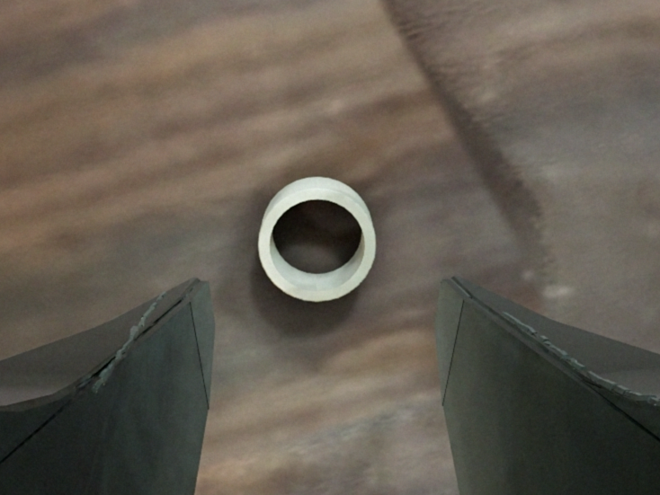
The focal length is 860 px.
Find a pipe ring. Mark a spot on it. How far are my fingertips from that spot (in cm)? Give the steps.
Where the fingertips would meet: pixel (323, 268), depth ≈ 12.7 cm
Pipe ring: pixel (330, 284), depth ≈ 15.8 cm
Ahead = object depth - fingertip depth = 15.8 - 12.7 = 3.1 cm
Right of the fingertips ≈ 0.1 cm
Down from the fingertips ≈ 0.6 cm
Distance = √(ahead² + right² + down²) = √(3.1² + 0.1² + 0.6²) = 3.2 cm
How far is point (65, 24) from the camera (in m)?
0.157
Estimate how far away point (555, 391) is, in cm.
7.4
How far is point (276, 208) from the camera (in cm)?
15.3
